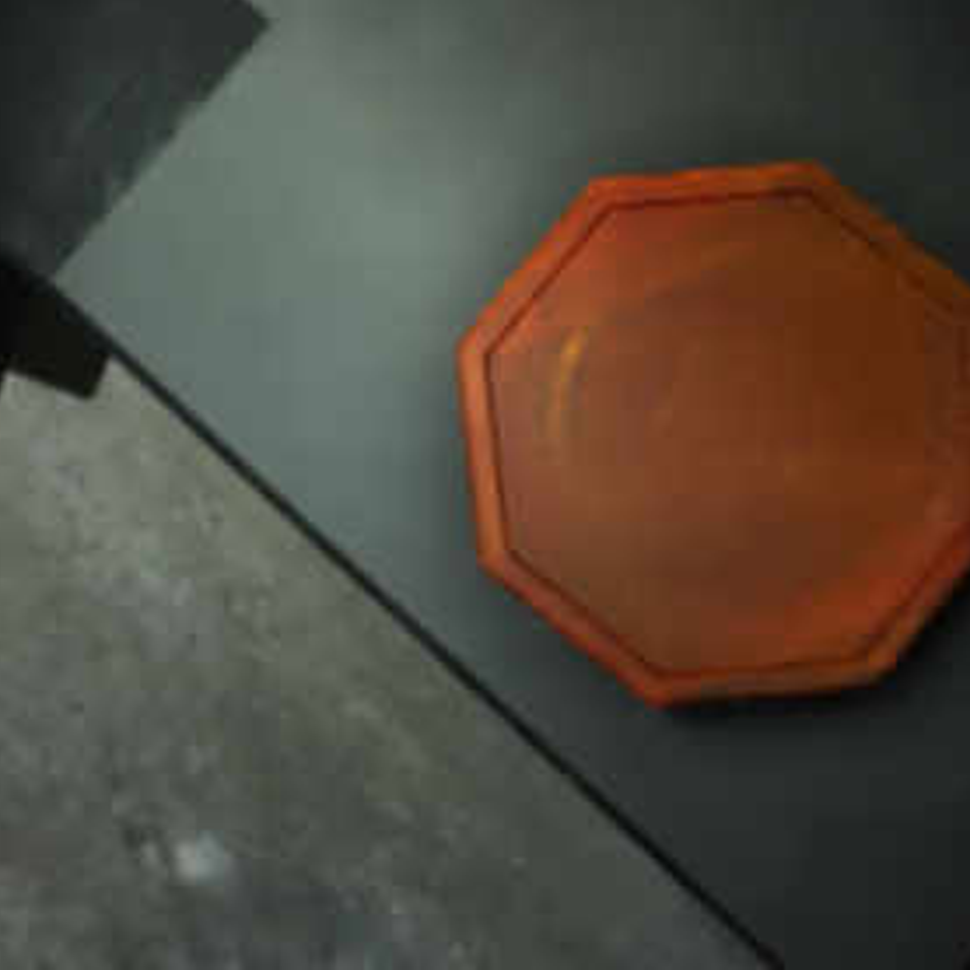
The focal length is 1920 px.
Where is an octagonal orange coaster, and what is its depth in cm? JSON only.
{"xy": [653, 477], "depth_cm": 22.9}
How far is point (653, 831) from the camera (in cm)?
23.5
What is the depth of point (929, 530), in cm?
22.9
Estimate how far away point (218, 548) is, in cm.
108.7
